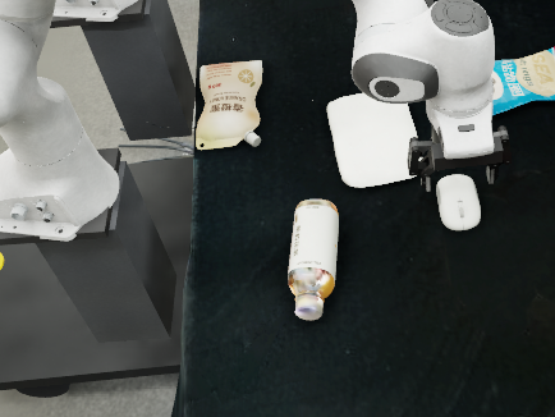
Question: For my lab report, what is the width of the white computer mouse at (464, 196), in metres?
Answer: 0.06 meters

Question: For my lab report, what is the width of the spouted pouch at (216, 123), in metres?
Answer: 0.09 meters

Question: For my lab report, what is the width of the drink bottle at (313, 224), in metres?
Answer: 0.07 meters

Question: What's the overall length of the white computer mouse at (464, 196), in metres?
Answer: 0.09 meters

